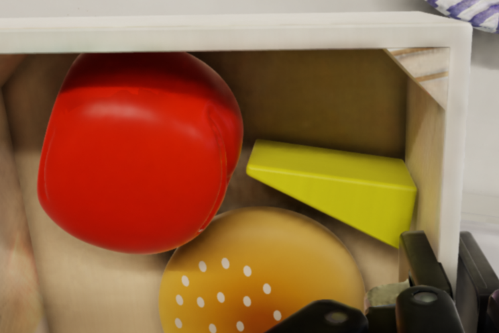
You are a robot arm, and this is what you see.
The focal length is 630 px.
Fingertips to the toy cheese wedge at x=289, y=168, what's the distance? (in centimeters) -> Around 4.7cm, I'd say.
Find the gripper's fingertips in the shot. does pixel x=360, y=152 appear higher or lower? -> In the shot, pixel x=360, y=152 appears higher than the gripper's fingertips.
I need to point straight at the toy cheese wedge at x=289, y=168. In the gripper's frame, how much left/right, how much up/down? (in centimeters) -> The gripper should go 3.8cm left and 2.5cm up.
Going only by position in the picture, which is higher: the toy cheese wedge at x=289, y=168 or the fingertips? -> The toy cheese wedge at x=289, y=168 is higher in the picture.
